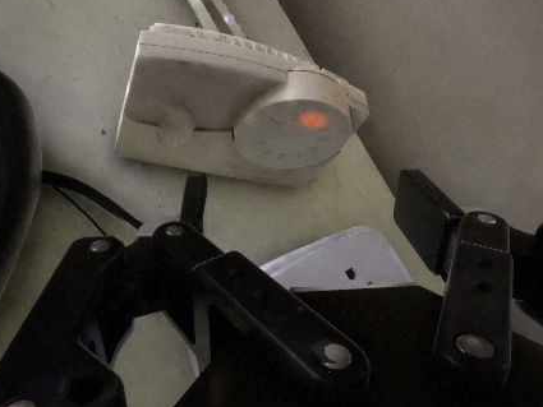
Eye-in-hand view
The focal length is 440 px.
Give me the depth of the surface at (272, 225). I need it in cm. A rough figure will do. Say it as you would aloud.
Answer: Twenty-four centimetres
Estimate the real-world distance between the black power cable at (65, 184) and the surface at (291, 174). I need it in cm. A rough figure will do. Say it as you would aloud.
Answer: Eleven centimetres
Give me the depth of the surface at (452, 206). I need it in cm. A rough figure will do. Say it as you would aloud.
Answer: Fourteen centimetres
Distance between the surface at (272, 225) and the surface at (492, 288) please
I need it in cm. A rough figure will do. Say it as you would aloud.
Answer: Sixteen centimetres
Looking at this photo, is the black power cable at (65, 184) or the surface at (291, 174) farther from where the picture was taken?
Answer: The surface at (291, 174)
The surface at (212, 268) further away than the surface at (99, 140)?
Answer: No
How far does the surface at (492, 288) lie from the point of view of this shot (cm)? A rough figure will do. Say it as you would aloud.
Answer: Nine centimetres
